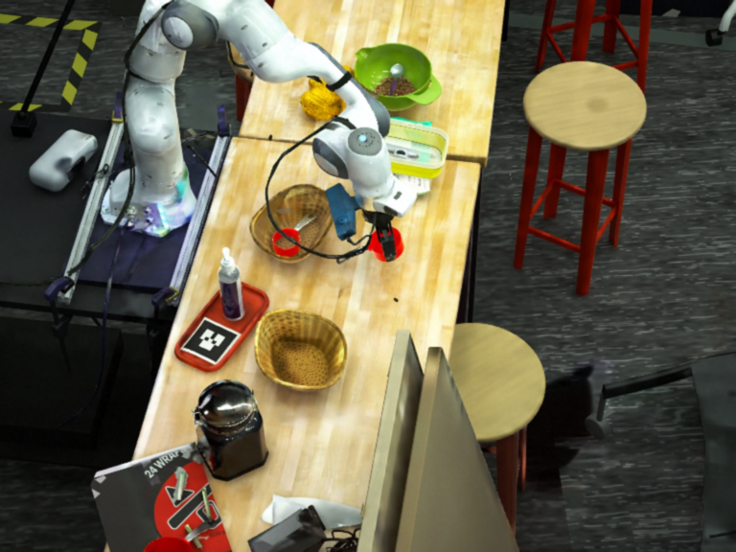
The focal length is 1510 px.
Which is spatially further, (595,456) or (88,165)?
(595,456)

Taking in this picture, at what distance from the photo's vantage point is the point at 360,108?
10.262 ft

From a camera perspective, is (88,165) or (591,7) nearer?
(88,165)

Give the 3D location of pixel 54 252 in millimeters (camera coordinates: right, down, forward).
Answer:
(-735, -55, 3532)

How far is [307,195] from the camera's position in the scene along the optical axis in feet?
11.243

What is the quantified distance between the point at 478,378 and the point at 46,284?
102.1 centimetres

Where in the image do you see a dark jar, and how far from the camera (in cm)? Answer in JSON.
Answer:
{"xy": [226, 420], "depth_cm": 289.2}

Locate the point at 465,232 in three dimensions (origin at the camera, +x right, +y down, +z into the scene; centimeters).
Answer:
(22.1, -9.9, 342.3)

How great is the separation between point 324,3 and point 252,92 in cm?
36.8

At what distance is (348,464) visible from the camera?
3.033 m

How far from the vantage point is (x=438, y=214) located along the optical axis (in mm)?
3459

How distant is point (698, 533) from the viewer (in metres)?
4.022

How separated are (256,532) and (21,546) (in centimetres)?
133.0

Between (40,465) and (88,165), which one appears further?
(40,465)

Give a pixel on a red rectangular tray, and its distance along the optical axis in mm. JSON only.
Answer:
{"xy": [208, 342], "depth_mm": 3224}

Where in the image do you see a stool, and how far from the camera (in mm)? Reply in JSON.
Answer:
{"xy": [610, 118], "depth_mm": 4087}

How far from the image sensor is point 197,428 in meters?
2.977

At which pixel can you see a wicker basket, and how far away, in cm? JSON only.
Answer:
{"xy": [314, 357], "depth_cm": 319.5}

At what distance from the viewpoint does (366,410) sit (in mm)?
3115

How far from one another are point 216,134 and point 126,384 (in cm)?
85.5

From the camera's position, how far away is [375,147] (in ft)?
9.945
